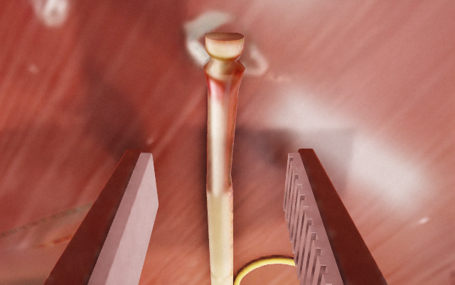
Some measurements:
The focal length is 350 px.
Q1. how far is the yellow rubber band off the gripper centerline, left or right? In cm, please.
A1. 2.1 cm to the right

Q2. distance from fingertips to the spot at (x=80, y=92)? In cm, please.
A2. roughly 4.7 cm

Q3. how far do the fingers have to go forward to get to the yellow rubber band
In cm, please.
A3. roughly 0.9 cm

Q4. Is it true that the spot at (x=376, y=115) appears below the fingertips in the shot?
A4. no

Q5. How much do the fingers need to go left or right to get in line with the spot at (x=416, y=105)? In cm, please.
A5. 5.8 cm to the right

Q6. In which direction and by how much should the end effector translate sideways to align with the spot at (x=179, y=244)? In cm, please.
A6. 1.6 cm to the left

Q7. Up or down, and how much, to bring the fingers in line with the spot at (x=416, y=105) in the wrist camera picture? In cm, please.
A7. 1.9 cm up

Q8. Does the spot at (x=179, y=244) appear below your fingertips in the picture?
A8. yes

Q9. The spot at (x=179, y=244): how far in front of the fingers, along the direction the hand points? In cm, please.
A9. roughly 1.1 cm

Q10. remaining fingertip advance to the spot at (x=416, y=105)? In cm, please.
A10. roughly 1.1 cm

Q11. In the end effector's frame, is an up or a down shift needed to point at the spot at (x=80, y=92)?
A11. up

